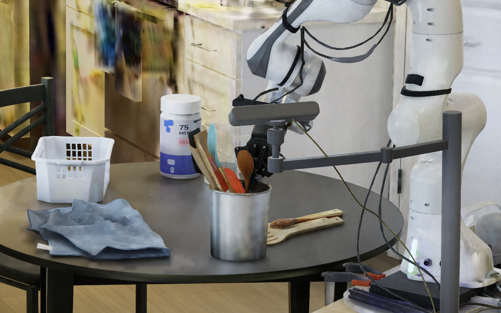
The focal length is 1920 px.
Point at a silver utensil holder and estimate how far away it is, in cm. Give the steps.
Pixel: (233, 214)
Endpoints: (240, 193), (242, 262)
Size in the image = sqrt((242 - 240)^2 + (262 - 193)^2) = 69 px
Actual size: about 16.0 cm
Distance = focal length * actual size / size in the image = 1920 * 16.0 / 69 = 445.2 cm
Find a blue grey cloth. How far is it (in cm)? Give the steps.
Pixel: (92, 221)
Endpoints: (26, 229), (151, 229)
Size in the image = 151 - 26 = 125 px
Actual size: about 29.0 cm
Distance = focal length * actual size / size in the image = 1920 * 29.0 / 125 = 445.4 cm
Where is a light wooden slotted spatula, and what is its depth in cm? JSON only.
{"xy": [281, 235], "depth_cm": 450.0}
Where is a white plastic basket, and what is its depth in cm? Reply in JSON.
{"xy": [92, 182], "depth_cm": 476.4}
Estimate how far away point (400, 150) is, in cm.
366.1
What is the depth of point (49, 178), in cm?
475.8
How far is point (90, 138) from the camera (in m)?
5.016
